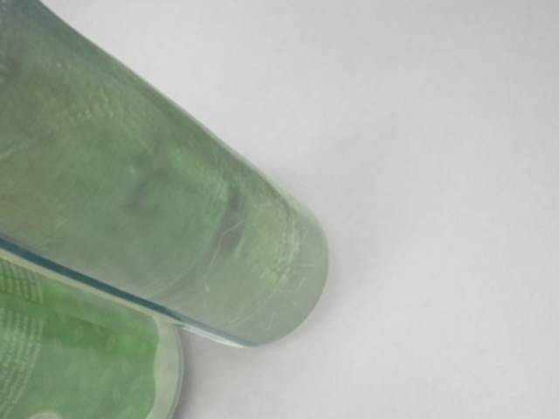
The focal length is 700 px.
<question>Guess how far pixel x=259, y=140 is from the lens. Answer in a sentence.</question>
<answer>The depth is 0.277 m.</answer>
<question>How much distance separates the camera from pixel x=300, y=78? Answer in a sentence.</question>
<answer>It's 0.278 m away.</answer>
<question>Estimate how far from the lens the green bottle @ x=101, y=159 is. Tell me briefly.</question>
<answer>Estimated at 0.147 m.</answer>
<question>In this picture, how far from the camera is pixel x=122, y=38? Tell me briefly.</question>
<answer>About 0.341 m from the camera.</answer>
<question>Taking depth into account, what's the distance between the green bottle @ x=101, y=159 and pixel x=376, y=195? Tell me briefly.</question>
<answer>Approximately 0.120 m.</answer>
